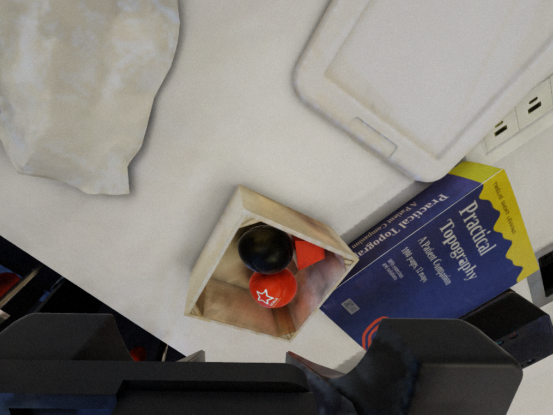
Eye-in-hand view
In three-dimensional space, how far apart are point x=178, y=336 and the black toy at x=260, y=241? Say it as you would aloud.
two hundred twenty-one millimetres

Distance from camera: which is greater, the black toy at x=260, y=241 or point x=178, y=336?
point x=178, y=336

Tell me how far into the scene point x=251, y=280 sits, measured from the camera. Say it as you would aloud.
two hundred sixty-two millimetres

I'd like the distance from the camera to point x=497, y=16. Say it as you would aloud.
two hundred ten millimetres

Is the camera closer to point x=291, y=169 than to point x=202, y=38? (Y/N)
N

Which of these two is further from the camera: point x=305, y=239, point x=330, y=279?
point x=330, y=279

